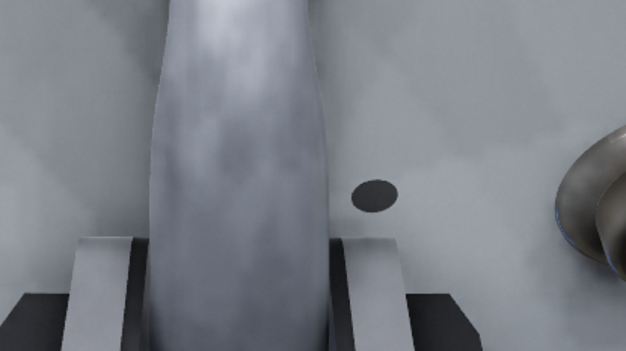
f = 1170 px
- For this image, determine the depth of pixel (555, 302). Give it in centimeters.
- 14.3 centimeters
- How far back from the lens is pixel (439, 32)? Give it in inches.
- 4.4 inches
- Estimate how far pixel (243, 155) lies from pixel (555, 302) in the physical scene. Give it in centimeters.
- 6.5 centimeters
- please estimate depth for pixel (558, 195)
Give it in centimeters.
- 12.9 centimeters
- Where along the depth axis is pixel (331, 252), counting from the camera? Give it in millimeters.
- 108 millimeters
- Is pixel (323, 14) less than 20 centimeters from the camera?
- yes
